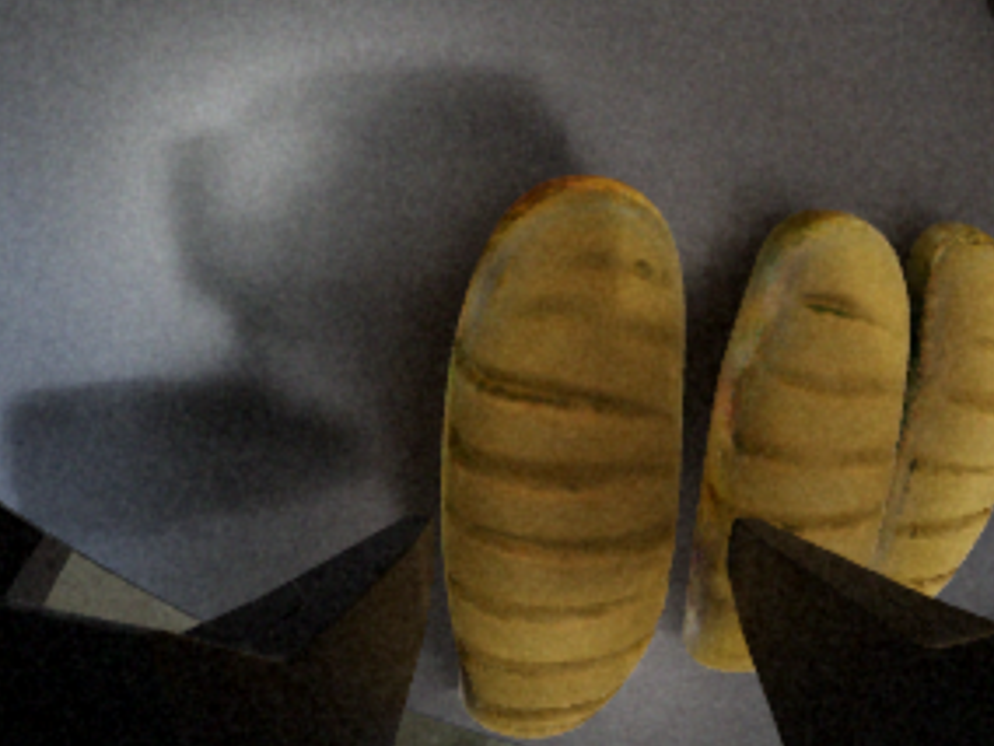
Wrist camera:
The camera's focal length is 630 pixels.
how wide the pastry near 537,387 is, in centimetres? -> I'd put it at 4 cm.
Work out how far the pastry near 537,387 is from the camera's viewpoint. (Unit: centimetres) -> Estimated at 10 cm.
